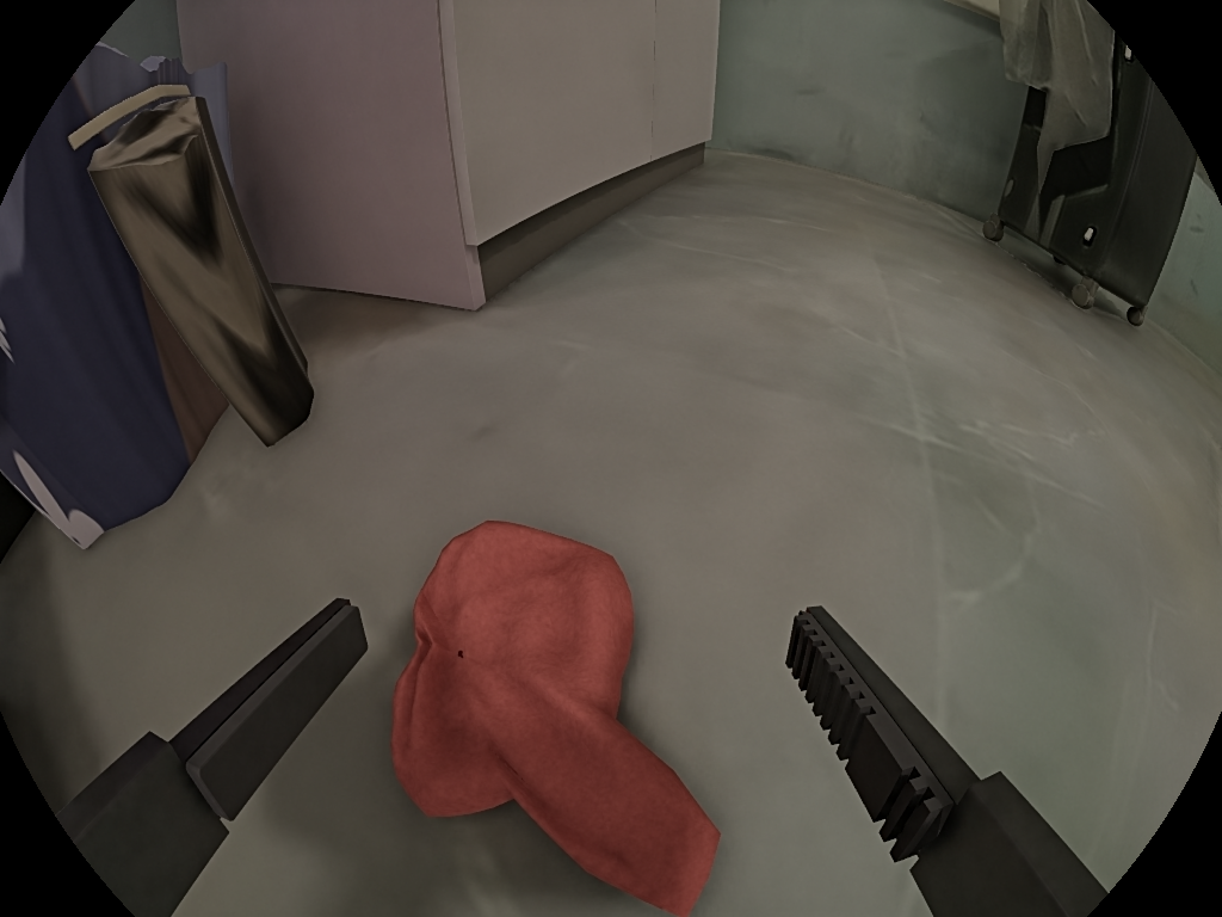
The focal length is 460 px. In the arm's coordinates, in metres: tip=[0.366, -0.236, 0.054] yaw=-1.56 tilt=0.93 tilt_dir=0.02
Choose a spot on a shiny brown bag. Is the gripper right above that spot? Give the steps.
Shiny brown bag: at (174, 256)
Going straight down, the gripper lands at: (589, 717)
Offset right in the picture ~ -0.261 m
Offset up in the picture ~ 0.174 m
Picture right, in the arm's axes = (cos(yaw), sin(yaw)) = (cos(-1.56), sin(-1.56)) = (0.011, -1.000)
Picture up, in the arm's axes = (-sin(yaw), cos(yaw)) = (1.000, 0.011)
Move = offset right * picture right + offset up * picture up = -0.261 * (0.011, -1.000) + 0.174 * (1.000, 0.011) = (0.171, 0.263) m
Target = tip + move = (0.366, -0.236) + (0.171, 0.263) = (0.537, 0.027) m
Length of the move = sqrt(0.171**2 + 0.263**2) = 0.314 m
Lined up (within 0.02 m)? 0.314 >= 0.02, so no
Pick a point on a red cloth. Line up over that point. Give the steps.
Red cloth: at (545, 640)
Going straight down, the gripper lands at: (589, 717)
Offset right in the picture ~ -0.019 m
Offset up in the picture ~ 0.033 m
Picture right, in the arm's axes = (cos(yaw), sin(yaw)) = (cos(-1.56), sin(-1.56)) = (0.011, -1.000)
Picture up, in the arm's axes = (-sin(yaw), cos(yaw)) = (1.000, 0.011)
Move = offset right * picture right + offset up * picture up = -0.019 * (0.011, -1.000) + 0.033 * (1.000, 0.011) = (0.033, 0.019) m
Target = tip + move = (0.366, -0.236) + (0.033, 0.019) = (0.399, -0.217) m
Length of the move = sqrt(0.033**2 + 0.019**2) = 0.038 m
Lined up already (within 0.02 m)? 0.038 >= 0.02, so no
